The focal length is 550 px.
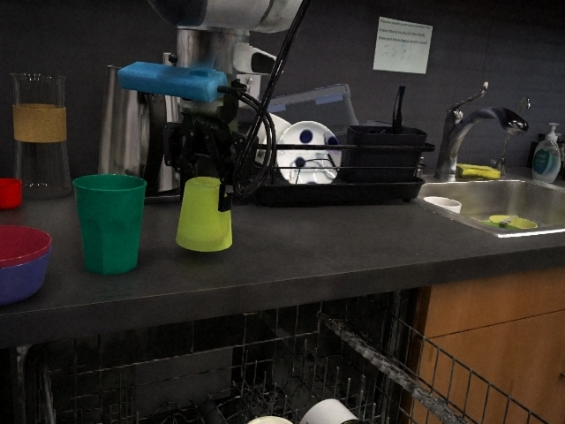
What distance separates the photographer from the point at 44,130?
948mm

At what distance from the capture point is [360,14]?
1348 mm

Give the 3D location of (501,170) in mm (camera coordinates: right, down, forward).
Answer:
(618, -116, 1547)

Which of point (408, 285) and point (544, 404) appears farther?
point (544, 404)

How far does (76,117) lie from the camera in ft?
3.651

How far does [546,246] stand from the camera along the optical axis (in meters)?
0.947

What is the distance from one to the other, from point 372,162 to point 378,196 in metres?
0.074

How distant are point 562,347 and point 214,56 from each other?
0.904 meters

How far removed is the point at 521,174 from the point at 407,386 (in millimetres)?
1118

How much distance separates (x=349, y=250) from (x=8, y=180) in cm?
58.2

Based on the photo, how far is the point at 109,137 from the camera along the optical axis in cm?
97.3

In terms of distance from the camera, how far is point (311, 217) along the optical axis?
1.000m

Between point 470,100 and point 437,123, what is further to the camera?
point 437,123

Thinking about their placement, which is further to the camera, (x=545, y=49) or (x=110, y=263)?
(x=545, y=49)

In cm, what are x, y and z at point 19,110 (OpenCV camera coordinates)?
(-44.8, -17.2, 93.6)

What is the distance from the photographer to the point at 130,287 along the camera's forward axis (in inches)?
25.53

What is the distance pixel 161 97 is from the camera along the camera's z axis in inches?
35.84
